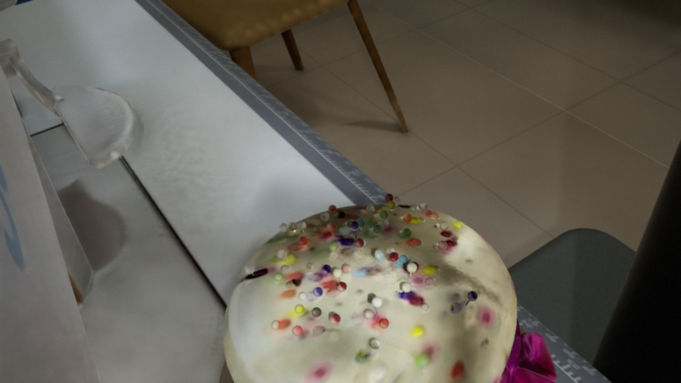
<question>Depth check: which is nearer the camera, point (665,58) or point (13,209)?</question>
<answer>point (13,209)</answer>
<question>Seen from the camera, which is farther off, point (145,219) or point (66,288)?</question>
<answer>point (145,219)</answer>
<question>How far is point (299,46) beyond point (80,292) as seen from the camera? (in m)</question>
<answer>1.742 meters</answer>
